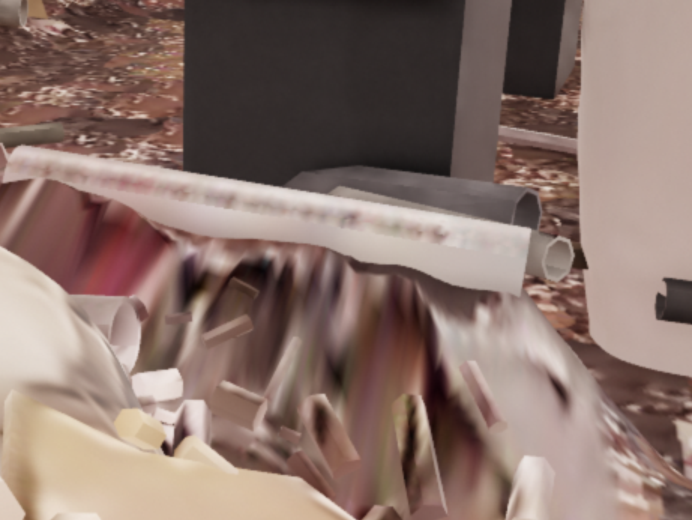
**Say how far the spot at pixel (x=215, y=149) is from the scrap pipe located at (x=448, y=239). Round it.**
8 in.

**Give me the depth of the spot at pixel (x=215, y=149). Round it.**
24 in.

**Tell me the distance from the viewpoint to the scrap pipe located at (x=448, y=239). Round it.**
17 in.

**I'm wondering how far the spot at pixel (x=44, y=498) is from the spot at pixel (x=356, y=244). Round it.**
10 in.

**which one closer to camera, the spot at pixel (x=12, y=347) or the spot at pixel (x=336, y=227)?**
The spot at pixel (x=12, y=347).

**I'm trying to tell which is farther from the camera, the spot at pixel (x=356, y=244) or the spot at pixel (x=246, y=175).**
The spot at pixel (x=246, y=175).

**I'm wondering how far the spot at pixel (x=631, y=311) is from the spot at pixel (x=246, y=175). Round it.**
8 in.

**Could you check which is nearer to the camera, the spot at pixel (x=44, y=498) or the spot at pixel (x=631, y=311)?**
The spot at pixel (x=44, y=498).

